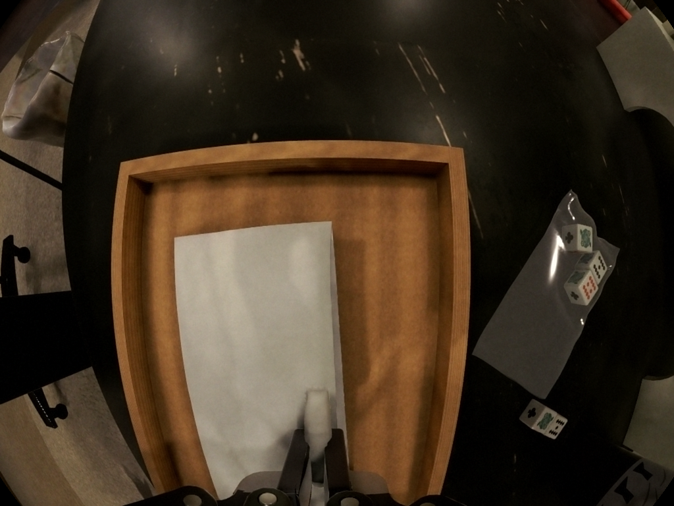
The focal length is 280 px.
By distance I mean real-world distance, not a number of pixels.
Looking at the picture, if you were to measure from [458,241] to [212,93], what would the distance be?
158mm

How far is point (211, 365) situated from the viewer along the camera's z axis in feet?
0.362

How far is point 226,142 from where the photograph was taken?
0.136 metres

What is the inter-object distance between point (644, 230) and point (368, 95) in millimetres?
259

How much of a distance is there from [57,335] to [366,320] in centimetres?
34.6

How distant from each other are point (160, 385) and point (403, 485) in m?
0.151

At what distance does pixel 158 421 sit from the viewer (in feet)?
0.394

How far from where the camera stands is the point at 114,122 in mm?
137

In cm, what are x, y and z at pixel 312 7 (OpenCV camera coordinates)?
(-1.7, -17.0, 14.0)

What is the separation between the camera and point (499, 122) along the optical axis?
137 mm

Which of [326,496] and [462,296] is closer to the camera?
[326,496]

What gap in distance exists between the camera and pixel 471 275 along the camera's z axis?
0.133 m

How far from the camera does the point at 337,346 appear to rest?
122 millimetres

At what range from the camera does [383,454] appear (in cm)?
12.1

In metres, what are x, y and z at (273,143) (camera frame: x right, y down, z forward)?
(-0.027, -0.046, 0.110)

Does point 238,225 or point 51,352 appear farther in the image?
point 51,352
